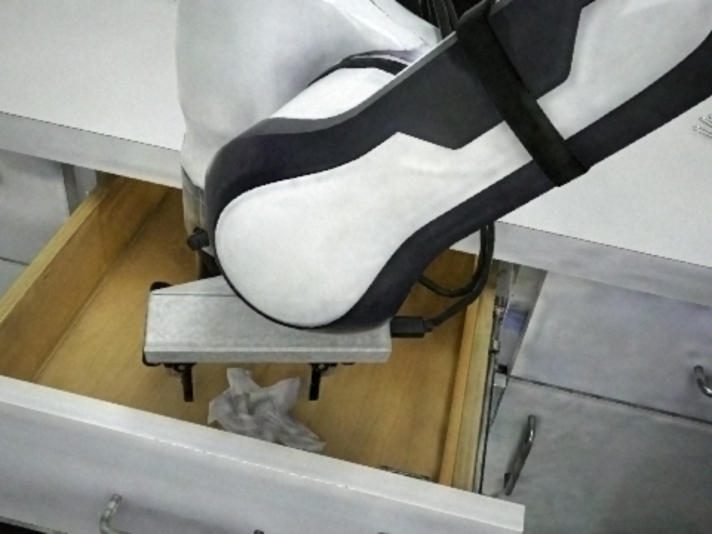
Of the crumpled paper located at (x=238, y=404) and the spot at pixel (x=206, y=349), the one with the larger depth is the crumpled paper located at (x=238, y=404).
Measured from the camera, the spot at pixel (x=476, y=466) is 561 mm away.
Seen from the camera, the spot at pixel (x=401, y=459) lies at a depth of 611 mm.
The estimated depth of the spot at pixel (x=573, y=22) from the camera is 226 mm.
